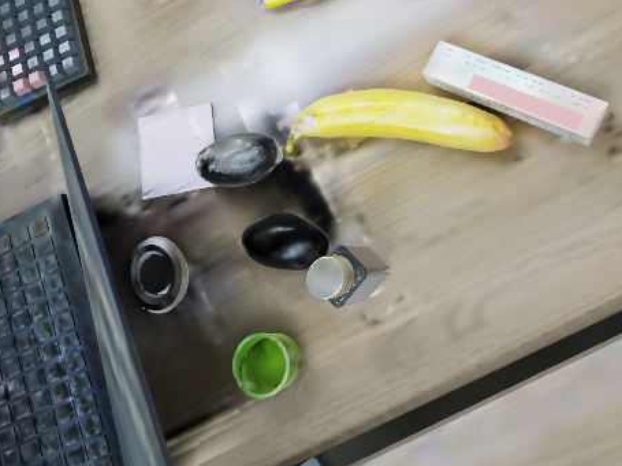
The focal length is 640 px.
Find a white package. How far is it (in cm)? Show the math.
Location: (457, 63)
Opposite edges: (429, 58), (599, 125)
Span in the image = √((599 - 429)² + (125 - 58)²) = 183 px
True span ≈ 14.3 cm
Distance from the camera = focal length · true span / span in the image = 640 · 14.3 / 183 = 50.0 cm
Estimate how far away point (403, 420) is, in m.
1.292
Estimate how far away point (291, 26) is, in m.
0.588
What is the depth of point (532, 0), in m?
0.538
